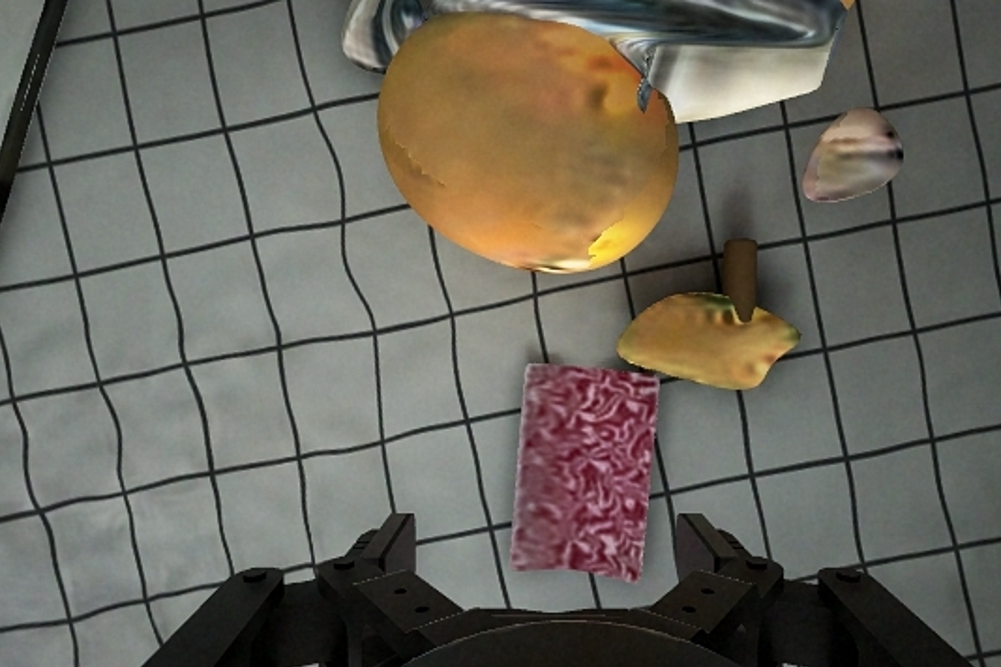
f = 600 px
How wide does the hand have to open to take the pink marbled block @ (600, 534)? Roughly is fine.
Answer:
5 centimetres
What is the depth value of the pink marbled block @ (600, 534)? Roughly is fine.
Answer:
25 centimetres
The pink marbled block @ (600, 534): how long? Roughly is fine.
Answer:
9 centimetres
